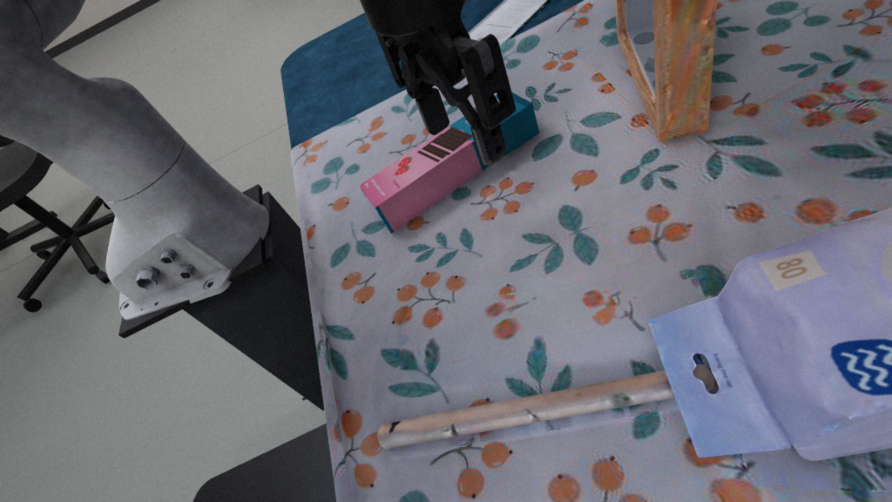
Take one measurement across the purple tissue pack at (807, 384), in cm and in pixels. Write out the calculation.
Actual size ≈ 12.2 cm
Edges: (765, 251), (831, 458)
Size in pixels = √((831 − 765)² + (458 − 251)²) = 217 px
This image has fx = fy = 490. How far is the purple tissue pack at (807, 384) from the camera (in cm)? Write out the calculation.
Depth = focal length × actual size ÷ size in pixels = 490 × 12.2 ÷ 217 = 27.5 cm
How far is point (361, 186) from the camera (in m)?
0.56
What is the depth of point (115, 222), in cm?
58.0
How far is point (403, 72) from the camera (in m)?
0.40
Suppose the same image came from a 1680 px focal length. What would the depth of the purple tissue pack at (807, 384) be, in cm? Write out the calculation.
Depth = focal length × actual size ÷ size in pixels = 1680 × 12.2 ÷ 217 = 94.5 cm
